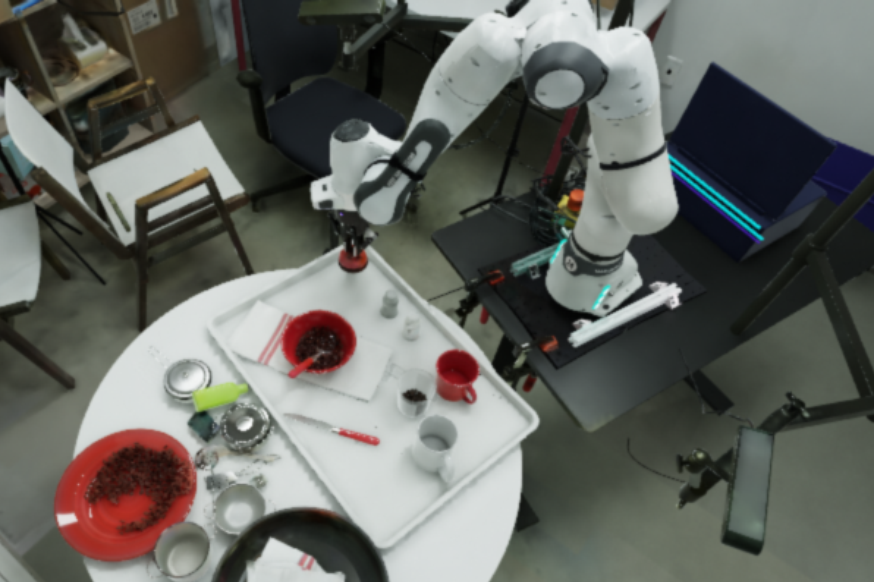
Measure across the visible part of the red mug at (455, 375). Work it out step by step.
Real span: about 11.0 cm
Endpoints: (453, 401), (459, 350)
Span in pixels = sqrt((459 - 453)^2 + (401 - 350)^2) = 51 px
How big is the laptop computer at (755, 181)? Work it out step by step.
Real span: about 39.4 cm
Endpoints: (674, 128), (807, 216)
Span in pixels = sqrt((807 - 674)^2 + (216 - 128)^2) = 159 px
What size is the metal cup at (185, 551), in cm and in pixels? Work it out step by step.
Real span: about 10.3 cm
Endpoints: (154, 547), (212, 556)
Span in pixels = sqrt((212 - 154)^2 + (556 - 547)^2) = 59 px
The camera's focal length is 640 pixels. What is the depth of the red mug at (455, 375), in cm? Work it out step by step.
Depth = focal length * real span / span in pixels = 640 * 11.0 / 51 = 138.0 cm
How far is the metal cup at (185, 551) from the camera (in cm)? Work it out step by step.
Depth = focal length * real span / span in pixels = 640 * 10.3 / 59 = 111.7 cm
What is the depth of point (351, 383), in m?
1.39
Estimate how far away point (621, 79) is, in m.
0.95
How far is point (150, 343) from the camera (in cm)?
143.4
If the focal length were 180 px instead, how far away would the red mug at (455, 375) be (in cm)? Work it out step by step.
Depth = focal length * real span / span in pixels = 180 * 11.0 / 51 = 38.8 cm
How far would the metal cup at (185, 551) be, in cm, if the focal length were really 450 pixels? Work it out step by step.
Depth = focal length * real span / span in pixels = 450 * 10.3 / 59 = 78.6 cm
